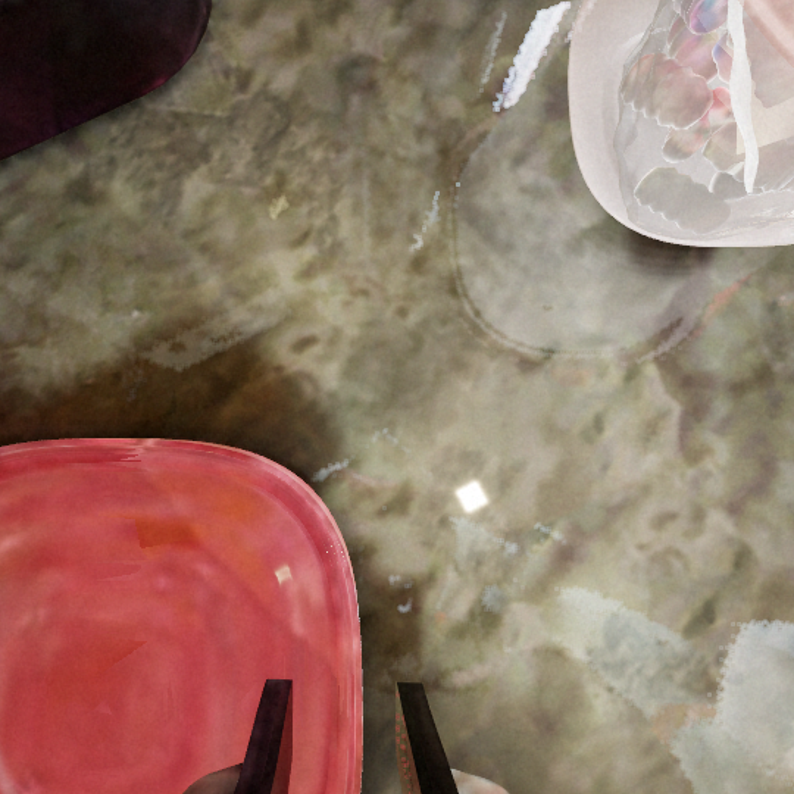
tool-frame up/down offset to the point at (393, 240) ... Up: 0.15 m.
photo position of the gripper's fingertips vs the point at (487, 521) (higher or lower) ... Lower.
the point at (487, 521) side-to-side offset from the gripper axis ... Right: 0.05 m.
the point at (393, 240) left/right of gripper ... Right.
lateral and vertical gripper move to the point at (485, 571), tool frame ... Right: 0.05 m, up: 0.03 m.
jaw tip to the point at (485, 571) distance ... 0.06 m.
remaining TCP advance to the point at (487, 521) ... 0.02 m.
